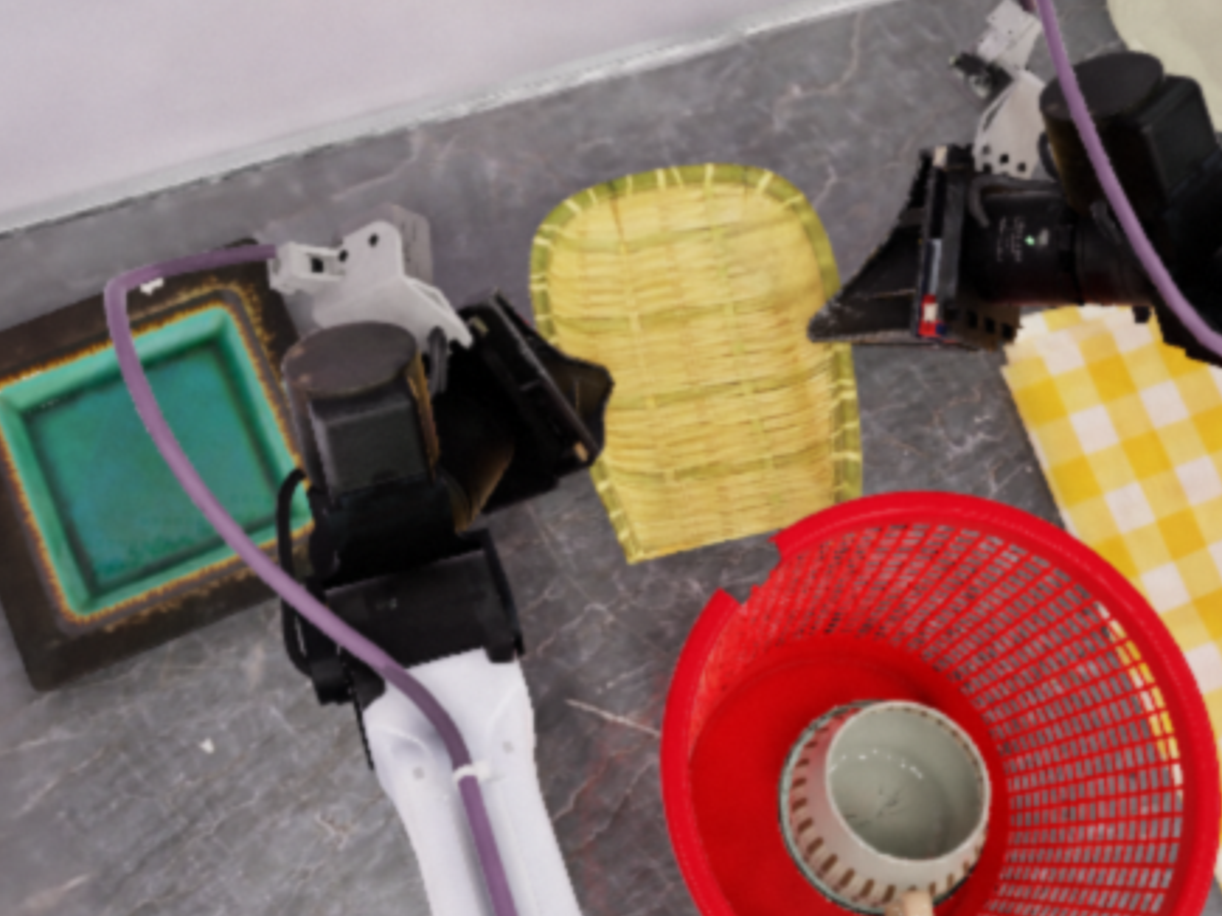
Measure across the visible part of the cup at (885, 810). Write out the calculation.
Real span ≈ 10.6 cm
Endpoints: (839, 893), (940, 713)
Span in pixels = √((940 − 839)² + (893 − 713)²) = 206 px
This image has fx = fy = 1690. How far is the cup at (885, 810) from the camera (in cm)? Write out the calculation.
Depth = focal length × real span / span in pixels = 1690 × 10.6 / 206 = 87.0 cm
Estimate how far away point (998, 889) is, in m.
0.91
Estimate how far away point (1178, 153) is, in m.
0.75
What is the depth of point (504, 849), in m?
0.58
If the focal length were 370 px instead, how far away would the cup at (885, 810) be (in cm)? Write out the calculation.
Depth = focal length × real span / span in pixels = 370 × 10.6 / 206 = 19.0 cm
